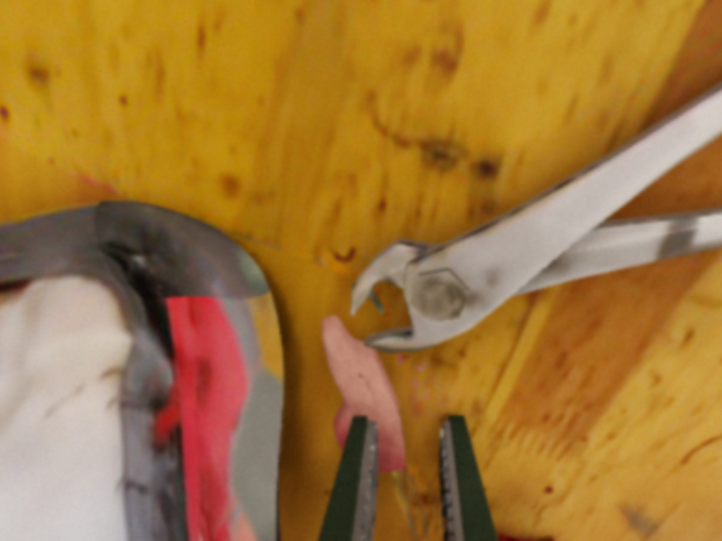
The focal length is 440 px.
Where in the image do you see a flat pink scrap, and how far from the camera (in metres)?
[371, 387], 0.134 metres

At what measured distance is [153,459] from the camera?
5.06 inches

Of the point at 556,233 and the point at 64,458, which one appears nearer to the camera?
the point at 556,233

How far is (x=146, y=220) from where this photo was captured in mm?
130

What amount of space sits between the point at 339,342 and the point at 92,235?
2.84 inches

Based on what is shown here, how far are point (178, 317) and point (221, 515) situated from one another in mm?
55

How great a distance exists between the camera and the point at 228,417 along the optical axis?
0.124 meters

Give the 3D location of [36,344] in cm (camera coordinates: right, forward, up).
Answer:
(-8.1, 12.4, -2.0)

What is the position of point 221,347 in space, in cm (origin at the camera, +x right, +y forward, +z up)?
(-3.7, 12.8, -2.3)

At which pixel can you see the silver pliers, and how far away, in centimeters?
(555, 233), 10.2 centimeters

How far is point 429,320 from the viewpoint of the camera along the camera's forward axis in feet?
0.377

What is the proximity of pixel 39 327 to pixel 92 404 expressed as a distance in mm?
24

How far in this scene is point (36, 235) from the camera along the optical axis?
0.397ft

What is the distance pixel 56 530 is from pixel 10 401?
0.035 meters

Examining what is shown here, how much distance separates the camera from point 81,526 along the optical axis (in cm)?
12.1

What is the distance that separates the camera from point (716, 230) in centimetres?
9.6

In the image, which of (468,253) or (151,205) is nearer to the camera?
(468,253)

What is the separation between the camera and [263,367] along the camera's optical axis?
124 mm
